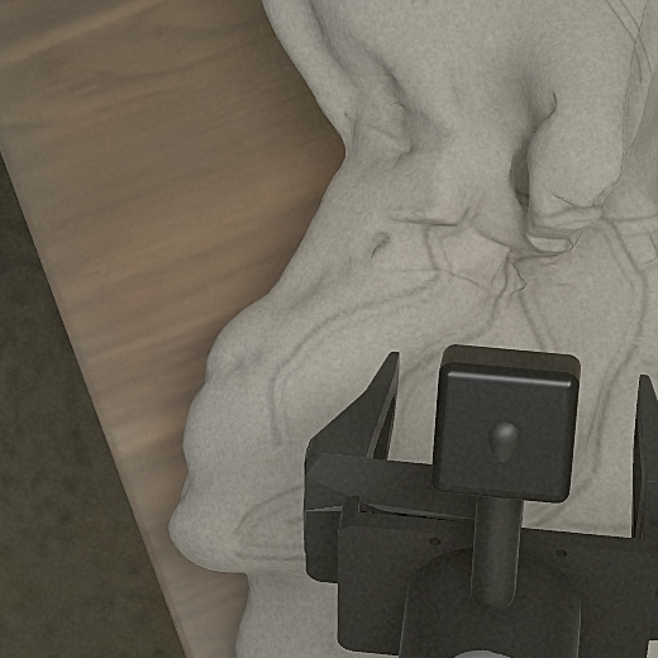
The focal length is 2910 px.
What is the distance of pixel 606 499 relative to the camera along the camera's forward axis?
1.12 m

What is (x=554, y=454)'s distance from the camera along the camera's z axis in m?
0.87

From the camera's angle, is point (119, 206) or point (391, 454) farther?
point (119, 206)

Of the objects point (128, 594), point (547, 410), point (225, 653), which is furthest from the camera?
point (128, 594)

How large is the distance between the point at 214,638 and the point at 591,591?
0.980 ft

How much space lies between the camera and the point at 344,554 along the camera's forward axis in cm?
93.1

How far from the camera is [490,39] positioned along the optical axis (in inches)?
42.93

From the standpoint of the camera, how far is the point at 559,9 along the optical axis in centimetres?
107.8

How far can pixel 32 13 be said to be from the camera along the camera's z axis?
48.92 inches

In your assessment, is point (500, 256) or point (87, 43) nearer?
point (500, 256)

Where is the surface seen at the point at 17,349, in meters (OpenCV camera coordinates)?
(-0.226, 0.015, 2.111)

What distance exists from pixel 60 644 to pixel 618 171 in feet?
3.58

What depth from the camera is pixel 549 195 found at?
107.2 cm

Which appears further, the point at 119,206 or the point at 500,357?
the point at 119,206

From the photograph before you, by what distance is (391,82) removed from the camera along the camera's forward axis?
1.11m

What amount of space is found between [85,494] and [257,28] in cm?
90.2

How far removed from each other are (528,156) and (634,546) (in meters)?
0.21

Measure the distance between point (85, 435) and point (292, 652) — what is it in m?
0.96

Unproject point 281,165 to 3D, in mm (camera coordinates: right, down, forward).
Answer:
(-20, -69, 1224)

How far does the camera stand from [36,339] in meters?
2.11

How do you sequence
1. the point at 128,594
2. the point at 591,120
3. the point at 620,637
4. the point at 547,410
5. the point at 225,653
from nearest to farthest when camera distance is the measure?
the point at 547,410 → the point at 620,637 → the point at 591,120 → the point at 225,653 → the point at 128,594

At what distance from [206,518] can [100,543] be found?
3.196ft

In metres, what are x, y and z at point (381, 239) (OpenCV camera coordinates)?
(0.020, -0.034, 1.110)
